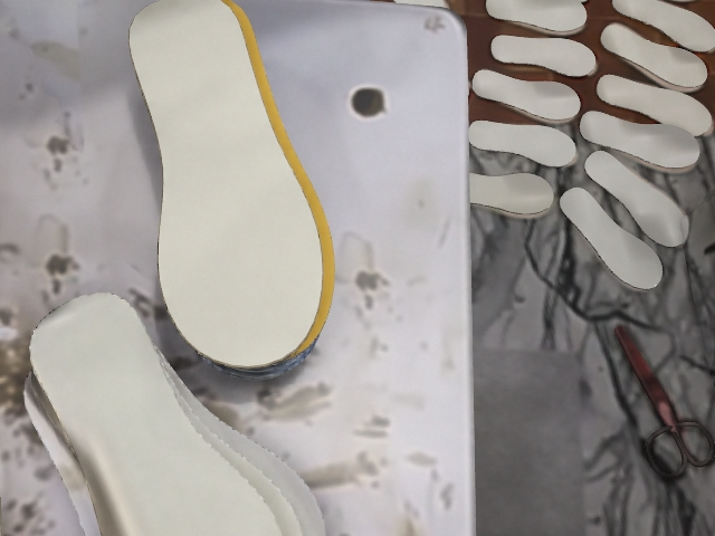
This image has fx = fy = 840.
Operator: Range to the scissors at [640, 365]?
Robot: 1.27 meters.
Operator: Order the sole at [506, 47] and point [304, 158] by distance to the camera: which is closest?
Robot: Point [304, 158].
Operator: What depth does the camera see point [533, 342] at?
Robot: 1.28 meters.
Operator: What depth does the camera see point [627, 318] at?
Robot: 1.30 meters.
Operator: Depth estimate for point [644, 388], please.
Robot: 1.26 meters.
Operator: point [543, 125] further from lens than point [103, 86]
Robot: Yes.
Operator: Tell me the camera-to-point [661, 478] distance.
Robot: 1.22 meters.
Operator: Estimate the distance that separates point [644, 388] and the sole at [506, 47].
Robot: 0.61 meters.
